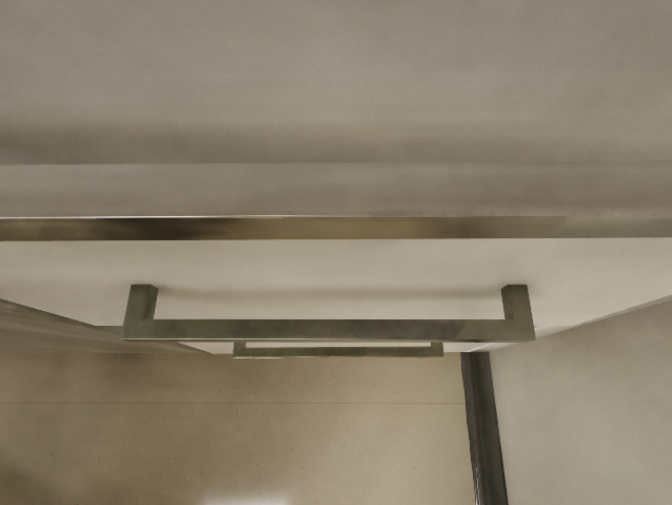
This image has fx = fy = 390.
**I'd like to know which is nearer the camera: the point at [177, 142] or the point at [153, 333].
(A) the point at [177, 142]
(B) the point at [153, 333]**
(A)

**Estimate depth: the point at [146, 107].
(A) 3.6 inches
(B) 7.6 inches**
(A)

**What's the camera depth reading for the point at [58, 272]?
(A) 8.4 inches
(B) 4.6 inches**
(A)

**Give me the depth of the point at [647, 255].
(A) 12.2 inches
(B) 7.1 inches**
(B)

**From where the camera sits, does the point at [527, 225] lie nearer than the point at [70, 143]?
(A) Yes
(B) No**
(A)

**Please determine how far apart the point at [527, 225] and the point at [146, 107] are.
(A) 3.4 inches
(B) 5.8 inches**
(A)

